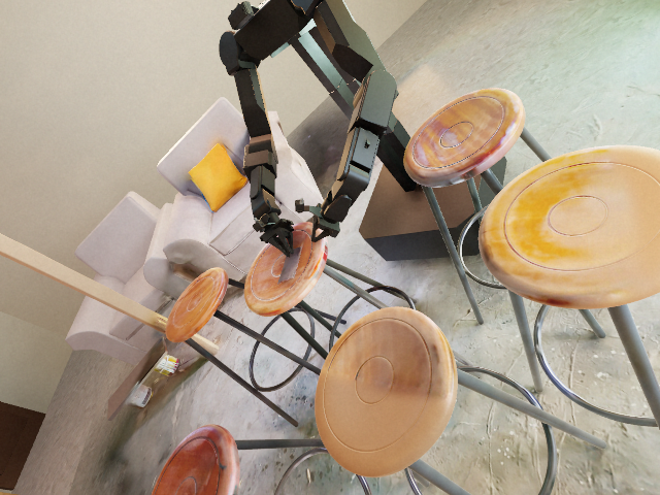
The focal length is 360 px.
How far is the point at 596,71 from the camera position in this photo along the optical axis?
69.22 inches

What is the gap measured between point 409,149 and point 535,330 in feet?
1.977

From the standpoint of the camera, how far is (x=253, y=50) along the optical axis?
1219 millimetres

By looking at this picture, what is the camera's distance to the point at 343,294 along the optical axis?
2.026m

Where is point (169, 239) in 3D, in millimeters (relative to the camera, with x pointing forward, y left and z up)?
(2405, 1078, 52)

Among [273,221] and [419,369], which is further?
[273,221]

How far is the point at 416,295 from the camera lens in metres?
1.697

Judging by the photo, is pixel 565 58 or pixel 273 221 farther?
pixel 565 58

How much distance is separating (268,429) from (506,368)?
47.10 inches

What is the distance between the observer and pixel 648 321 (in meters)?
1.084

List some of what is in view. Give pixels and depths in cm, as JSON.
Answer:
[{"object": "orange wooden stool", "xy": [256, 287], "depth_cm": 113.3}, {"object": "dark rectangular sheet", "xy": [290, 269], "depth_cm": 106.5}, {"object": "orange cushion", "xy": [215, 171], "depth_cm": 265.5}]

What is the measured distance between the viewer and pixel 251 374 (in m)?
1.635

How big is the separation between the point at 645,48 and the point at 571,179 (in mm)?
1653

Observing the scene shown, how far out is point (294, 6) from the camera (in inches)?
41.53

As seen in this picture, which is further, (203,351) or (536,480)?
(203,351)

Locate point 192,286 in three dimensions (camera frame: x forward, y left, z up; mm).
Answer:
(1461, 562, -158)

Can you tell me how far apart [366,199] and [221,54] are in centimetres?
134.3

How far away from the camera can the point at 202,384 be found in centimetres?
243.0
